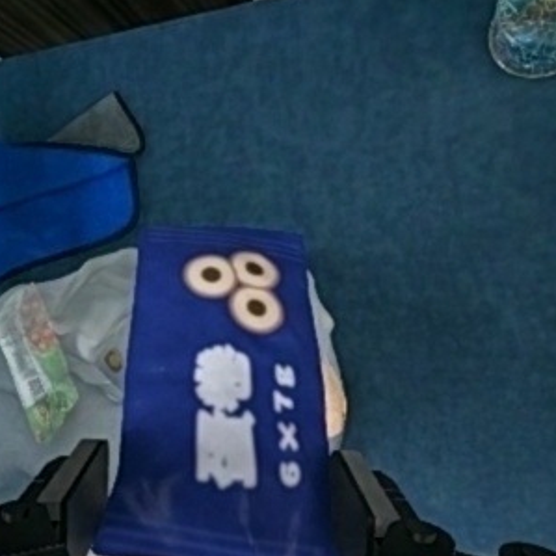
What depth would a depth sensor at the camera report for the grey cloth @ (x=106, y=114)? Tell me briefly.
Close to 646 mm.
For this image, determine the depth of the blue cookie packet @ (x=259, y=469). Answer in a sentence.
I'd estimate 137 mm.
Is the gap between the camera and the blue cloth @ (x=71, y=194) smaller than 900 mm?
Yes.
So how far away from us is the clear round jar @ (x=525, y=60) in this picture? Tell me briefly.
Depth: 524 mm.
Distance of the point at (x=93, y=484) from the lens? Tell me briefly.
Somewhere near 124 mm.
Is the point at (x=212, y=374) nearer to the point the photo was taken from than the point at (x=196, y=276)?
Yes.
Compute the depth of the point at (x=289, y=279) in camera coordinates. Tell me briefly.
188 mm.
what is distance of the point at (x=266, y=344) to the camera
Answer in a sentence.
It's roughly 165 mm from the lens.
